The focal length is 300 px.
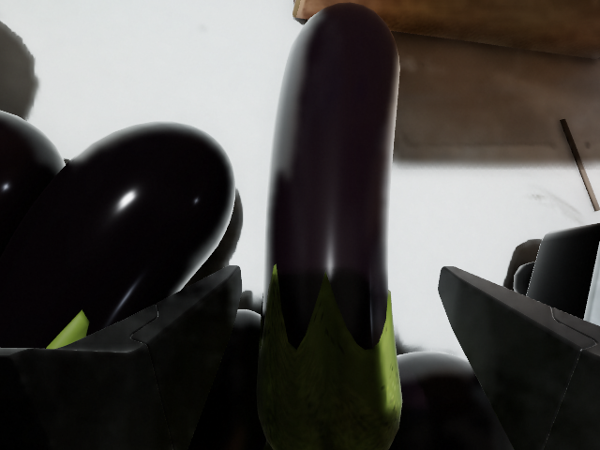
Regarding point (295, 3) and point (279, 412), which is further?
point (295, 3)

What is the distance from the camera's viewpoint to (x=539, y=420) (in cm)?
6.3

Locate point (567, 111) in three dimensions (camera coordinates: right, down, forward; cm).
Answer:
(22.7, -9.6, 25.0)

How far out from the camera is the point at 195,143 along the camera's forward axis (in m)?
0.116

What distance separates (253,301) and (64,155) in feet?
0.391

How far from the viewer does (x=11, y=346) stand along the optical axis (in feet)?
0.295

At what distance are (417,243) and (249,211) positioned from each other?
0.351 ft

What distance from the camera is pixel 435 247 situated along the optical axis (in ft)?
0.632

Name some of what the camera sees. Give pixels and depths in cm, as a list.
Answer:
- thin brown strip (596, 206): 23.2 cm
- purple eggplant (344, 105): 12.1 cm

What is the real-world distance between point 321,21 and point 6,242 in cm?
15.5

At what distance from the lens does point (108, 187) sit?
0.321ft

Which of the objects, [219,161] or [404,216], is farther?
[404,216]

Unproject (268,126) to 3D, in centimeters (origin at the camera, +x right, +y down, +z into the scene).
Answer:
(-1.9, -5.9, 18.1)

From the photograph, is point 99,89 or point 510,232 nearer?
point 99,89

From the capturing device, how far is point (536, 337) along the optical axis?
0.207 ft

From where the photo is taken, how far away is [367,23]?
138 millimetres

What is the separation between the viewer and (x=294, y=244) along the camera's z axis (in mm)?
107

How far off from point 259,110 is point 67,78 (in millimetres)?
99
